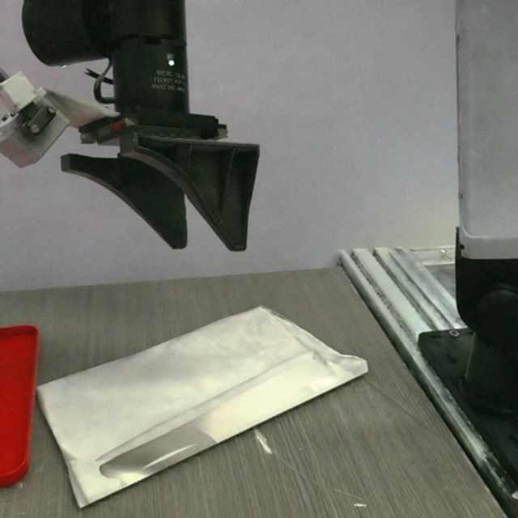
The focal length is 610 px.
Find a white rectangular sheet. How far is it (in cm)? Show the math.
Location: (221, 384)
Edge pixels: (59, 446), (324, 344)
Size in pixels = √((324 − 59)² + (446 − 344)²) = 284 px
Real size ≈ 25.3 cm
Depth = focal length × real size / size in pixels = 610 × 25.3 / 284 = 54.3 cm
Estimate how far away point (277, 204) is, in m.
0.754
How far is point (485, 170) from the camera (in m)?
0.423
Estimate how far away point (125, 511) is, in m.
0.420
